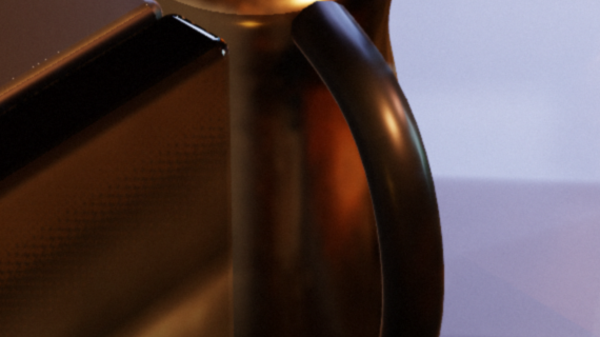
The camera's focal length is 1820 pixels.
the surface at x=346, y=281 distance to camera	78.4 cm.
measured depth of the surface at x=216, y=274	58.3 cm.
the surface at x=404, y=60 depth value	102.7 cm.
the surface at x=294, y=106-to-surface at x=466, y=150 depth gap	23.7 cm.
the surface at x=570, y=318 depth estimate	87.3 cm.
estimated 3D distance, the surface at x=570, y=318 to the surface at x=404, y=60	21.5 cm.
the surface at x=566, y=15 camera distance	106.2 cm.
